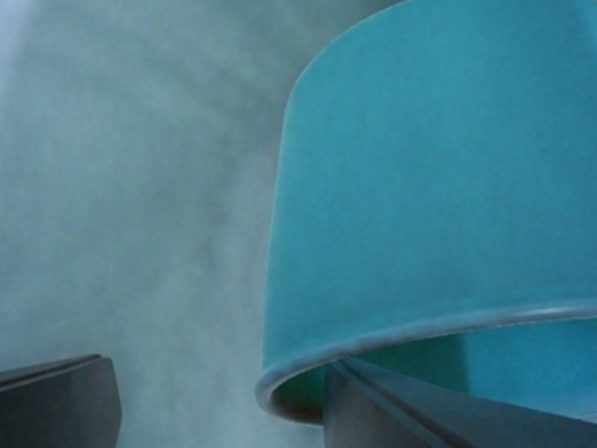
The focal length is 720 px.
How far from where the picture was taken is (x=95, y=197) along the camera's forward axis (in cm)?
11.6

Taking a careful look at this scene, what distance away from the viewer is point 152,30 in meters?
0.114

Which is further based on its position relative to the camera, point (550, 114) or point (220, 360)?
point (220, 360)

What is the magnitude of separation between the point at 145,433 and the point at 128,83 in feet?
0.209

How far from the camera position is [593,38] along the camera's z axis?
0.248 ft

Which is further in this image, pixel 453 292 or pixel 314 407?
pixel 314 407

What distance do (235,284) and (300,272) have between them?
6.7 cm

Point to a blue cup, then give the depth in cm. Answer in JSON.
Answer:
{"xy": [555, 133], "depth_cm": 6.7}

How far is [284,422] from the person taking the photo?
131 mm

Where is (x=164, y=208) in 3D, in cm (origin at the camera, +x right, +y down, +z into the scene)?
(-2.4, -0.3, 12.8)

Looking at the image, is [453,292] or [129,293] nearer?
[453,292]

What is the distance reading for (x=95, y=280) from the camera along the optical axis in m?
0.119

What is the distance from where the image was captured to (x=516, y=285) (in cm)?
6.1

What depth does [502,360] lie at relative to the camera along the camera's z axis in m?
0.107

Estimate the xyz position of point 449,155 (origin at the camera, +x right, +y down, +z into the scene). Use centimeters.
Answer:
(1.4, -0.6, 6.8)

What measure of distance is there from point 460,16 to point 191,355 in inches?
3.39

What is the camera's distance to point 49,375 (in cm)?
6.9
